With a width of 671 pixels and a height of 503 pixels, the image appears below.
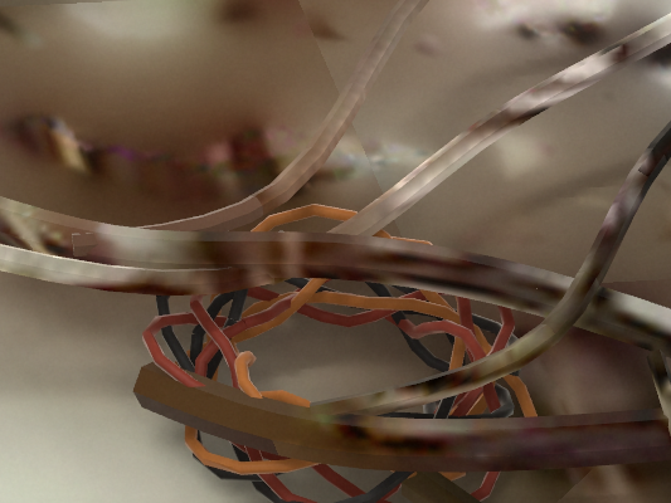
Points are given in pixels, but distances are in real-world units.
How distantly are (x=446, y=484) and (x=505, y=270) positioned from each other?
3.9 cm

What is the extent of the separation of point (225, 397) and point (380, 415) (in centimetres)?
2.7

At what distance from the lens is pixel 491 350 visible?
570 millimetres

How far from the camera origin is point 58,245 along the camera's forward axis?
572 millimetres

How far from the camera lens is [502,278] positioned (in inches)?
22.16

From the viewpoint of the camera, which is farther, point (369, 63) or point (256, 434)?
point (369, 63)

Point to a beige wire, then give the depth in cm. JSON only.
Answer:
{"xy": [531, 102], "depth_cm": 59.8}

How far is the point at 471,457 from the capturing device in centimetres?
54.3

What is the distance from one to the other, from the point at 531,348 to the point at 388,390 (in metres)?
0.026

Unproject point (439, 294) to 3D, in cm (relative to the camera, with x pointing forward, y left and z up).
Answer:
(58.6, -1.9, -0.8)

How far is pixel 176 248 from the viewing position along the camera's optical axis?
0.565 metres

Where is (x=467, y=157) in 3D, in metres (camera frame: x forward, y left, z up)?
(0.595, -0.024, 0.017)

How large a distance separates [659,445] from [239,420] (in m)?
0.072

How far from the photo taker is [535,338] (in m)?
0.552

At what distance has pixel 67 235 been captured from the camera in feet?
1.875

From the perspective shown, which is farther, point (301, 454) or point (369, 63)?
point (369, 63)

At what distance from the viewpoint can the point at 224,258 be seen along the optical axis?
56.5 cm
